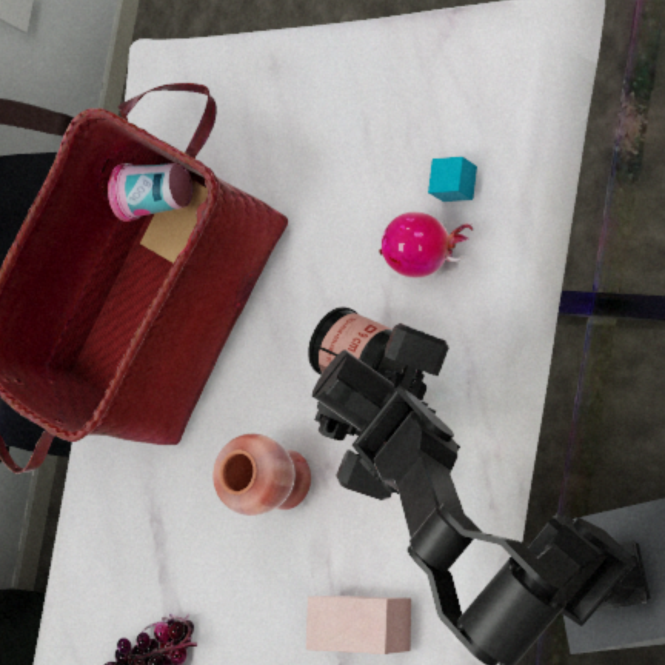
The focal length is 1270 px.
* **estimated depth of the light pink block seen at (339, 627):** 1.42 meters.
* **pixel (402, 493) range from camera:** 1.12 meters.
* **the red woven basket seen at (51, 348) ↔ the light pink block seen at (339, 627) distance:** 0.58 meters.
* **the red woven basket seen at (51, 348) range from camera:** 1.72 meters.
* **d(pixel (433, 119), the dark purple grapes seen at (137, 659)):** 0.76 meters.
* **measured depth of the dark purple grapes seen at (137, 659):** 1.57 meters.
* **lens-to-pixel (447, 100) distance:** 1.54 meters.
